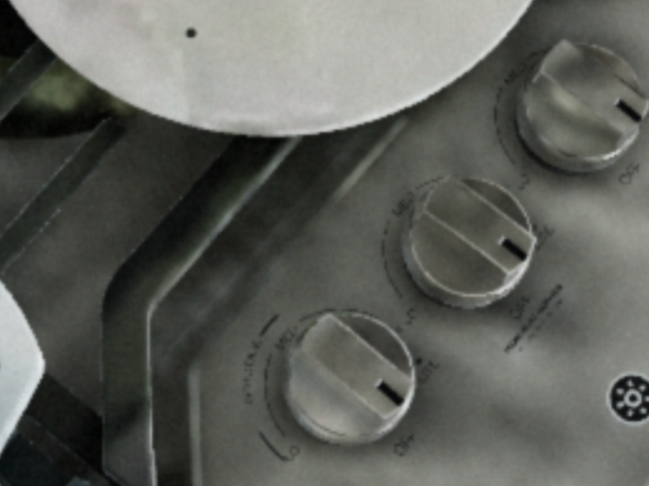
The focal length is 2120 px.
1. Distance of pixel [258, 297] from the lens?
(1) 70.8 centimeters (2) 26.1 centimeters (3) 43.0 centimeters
1
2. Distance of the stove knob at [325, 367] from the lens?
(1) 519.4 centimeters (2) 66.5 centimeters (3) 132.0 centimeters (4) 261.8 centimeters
2
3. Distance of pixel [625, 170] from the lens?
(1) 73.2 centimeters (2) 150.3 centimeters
1
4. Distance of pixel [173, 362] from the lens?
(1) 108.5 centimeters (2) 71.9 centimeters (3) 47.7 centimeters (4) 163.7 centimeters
2
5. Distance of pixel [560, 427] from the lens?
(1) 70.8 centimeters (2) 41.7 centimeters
1
